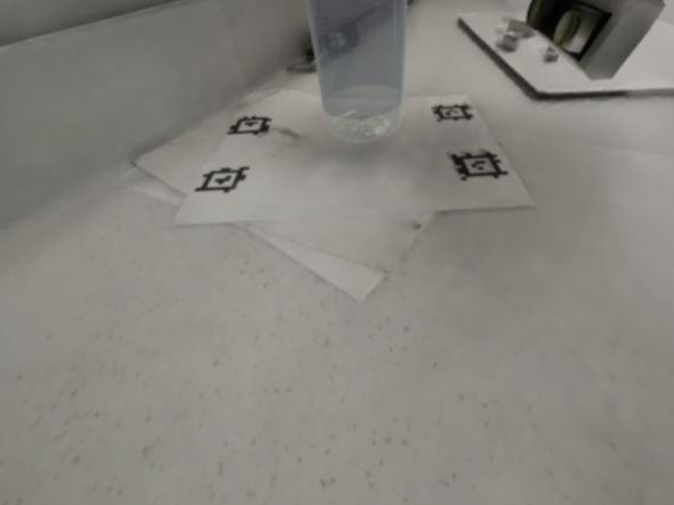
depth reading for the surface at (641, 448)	109 mm
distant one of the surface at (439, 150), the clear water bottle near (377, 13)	The surface at (439, 150)
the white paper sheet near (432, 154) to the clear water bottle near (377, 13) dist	115 mm
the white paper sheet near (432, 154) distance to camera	259 mm
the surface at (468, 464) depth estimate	112 mm
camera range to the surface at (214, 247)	208 mm
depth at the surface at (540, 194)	215 mm
